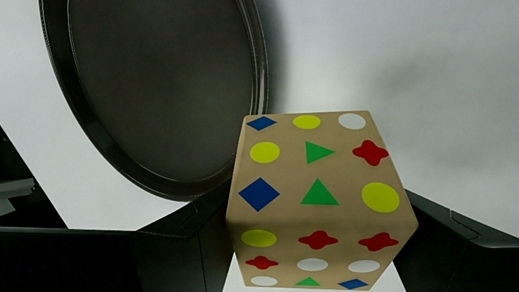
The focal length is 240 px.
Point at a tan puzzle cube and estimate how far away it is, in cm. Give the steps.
Pixel: (329, 176)
Opposite edges: (228, 200), (409, 200)
Apparent span = 409 - 228 = 181 px
True span ≈ 5.5 cm
Distance from the camera = focal length × true span / apparent span = 240 × 5.5 / 181 = 7.3 cm
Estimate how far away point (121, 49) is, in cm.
24.1
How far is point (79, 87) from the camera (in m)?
0.287
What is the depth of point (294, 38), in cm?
17.1
